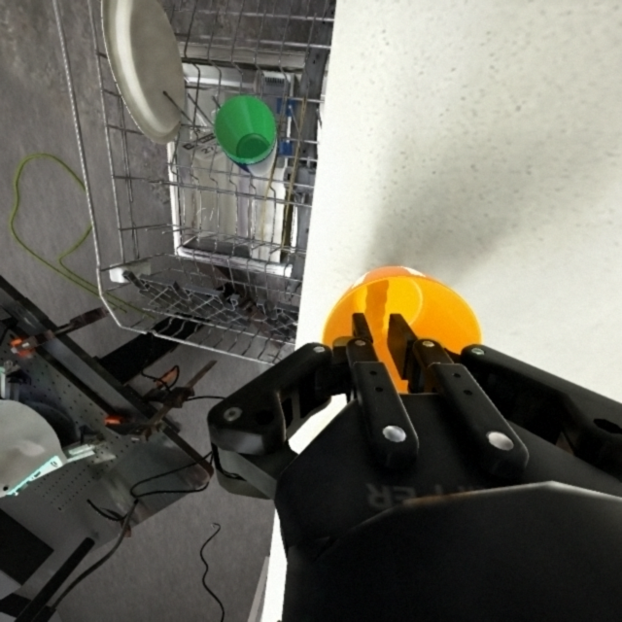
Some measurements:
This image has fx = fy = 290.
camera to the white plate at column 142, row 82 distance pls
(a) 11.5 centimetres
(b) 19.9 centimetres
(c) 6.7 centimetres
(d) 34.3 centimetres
(d) 34.3 centimetres

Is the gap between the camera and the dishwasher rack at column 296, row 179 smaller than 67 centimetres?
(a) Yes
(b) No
(a) Yes

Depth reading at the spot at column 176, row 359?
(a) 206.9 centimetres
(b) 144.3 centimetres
(b) 144.3 centimetres

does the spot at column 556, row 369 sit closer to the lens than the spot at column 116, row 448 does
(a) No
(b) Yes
(b) Yes

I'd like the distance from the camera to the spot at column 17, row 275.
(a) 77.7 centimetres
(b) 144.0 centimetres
(b) 144.0 centimetres

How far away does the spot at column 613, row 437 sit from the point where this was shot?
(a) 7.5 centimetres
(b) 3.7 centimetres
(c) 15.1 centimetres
(a) 7.5 centimetres

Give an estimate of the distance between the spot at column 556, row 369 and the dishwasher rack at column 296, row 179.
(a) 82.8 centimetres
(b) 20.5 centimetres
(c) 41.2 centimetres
(c) 41.2 centimetres

